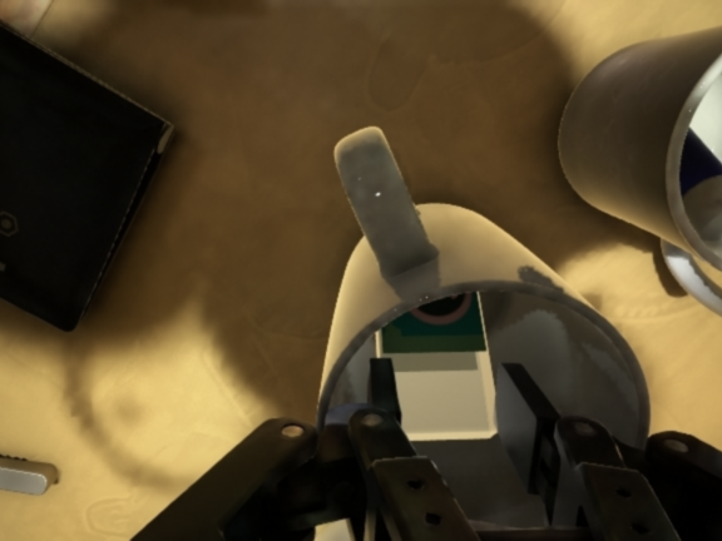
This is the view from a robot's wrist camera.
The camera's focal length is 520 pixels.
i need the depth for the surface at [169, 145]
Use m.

0.236 meters

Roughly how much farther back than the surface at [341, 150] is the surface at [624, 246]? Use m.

0.108 meters

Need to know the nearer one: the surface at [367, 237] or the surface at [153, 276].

the surface at [367, 237]

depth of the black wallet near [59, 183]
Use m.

0.224 meters

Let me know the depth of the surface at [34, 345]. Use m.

0.268 meters

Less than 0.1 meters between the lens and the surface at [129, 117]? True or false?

false

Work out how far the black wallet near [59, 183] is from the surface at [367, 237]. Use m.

0.160 meters

